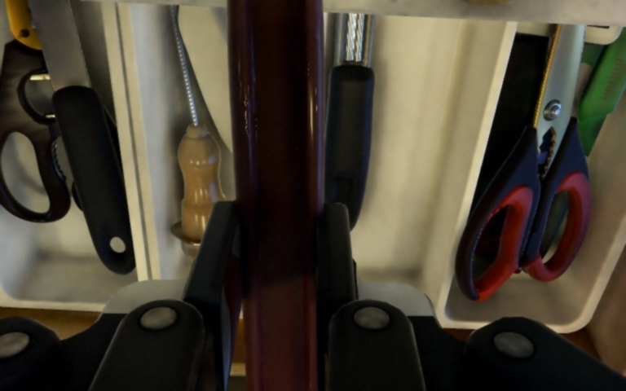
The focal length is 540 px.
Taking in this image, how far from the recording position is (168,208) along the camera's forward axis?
1.116 ft

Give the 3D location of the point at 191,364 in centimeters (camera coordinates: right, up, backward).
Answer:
(-1.6, -2.2, -6.9)

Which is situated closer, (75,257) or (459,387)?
(459,387)

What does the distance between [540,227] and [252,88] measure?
275mm

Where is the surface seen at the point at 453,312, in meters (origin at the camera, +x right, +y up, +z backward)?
(0.094, -0.078, -0.361)

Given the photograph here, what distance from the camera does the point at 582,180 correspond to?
1.050ft

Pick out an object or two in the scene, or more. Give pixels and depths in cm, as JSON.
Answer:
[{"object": "red handled scissors", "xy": [561, 143], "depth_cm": 30.5}]

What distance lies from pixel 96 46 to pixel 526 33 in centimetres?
23.8

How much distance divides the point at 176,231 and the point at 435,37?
0.640ft

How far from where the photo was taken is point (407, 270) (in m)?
0.39

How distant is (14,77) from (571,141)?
1.015 ft

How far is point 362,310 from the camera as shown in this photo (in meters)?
0.08

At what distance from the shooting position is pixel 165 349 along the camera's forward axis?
0.07 meters

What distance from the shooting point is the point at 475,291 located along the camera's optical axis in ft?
1.09

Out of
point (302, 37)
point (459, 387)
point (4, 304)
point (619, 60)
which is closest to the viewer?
point (459, 387)

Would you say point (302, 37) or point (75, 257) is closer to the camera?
point (302, 37)

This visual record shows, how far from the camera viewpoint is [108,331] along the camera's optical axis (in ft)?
0.27

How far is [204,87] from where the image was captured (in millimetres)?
302
